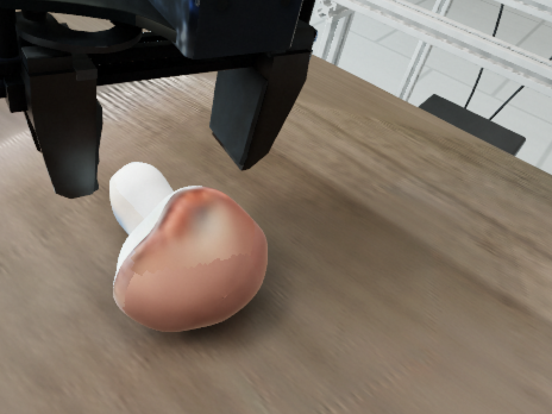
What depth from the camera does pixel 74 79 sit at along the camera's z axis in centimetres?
12.1

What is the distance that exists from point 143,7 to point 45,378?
0.374 feet

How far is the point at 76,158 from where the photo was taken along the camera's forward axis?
140mm

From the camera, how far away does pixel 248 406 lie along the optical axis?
0.163 meters

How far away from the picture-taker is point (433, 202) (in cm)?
25.8

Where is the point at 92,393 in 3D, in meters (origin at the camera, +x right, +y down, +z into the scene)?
(-0.057, 0.057, 0.154)

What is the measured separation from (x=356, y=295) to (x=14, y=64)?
0.478 ft

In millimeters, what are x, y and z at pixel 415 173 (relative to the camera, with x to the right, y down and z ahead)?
(71, -18, 273)

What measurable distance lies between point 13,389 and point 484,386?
15.7 centimetres

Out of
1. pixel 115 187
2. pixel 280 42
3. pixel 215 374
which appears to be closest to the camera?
pixel 280 42

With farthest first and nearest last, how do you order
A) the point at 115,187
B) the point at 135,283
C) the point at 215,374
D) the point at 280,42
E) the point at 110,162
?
the point at 110,162
the point at 115,187
the point at 215,374
the point at 135,283
the point at 280,42

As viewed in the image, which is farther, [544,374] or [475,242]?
[475,242]

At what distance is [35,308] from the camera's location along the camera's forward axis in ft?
0.556

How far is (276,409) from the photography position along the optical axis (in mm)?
165

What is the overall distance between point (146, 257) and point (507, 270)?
163 mm

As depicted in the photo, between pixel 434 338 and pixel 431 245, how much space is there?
1.95 inches

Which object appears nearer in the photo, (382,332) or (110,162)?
(382,332)

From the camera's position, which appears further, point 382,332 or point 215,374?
point 382,332

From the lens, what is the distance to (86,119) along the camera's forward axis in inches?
5.17

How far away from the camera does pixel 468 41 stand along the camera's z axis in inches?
17.56

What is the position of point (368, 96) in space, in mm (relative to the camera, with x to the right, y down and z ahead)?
(56, -68, 322)

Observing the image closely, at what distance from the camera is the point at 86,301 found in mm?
176

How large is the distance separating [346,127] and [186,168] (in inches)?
3.96
